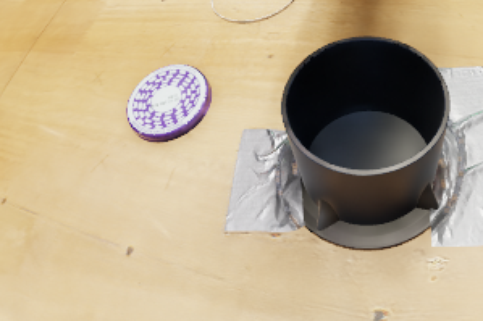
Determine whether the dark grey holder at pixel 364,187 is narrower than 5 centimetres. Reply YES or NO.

NO

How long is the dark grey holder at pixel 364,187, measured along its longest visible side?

about 11.4 centimetres

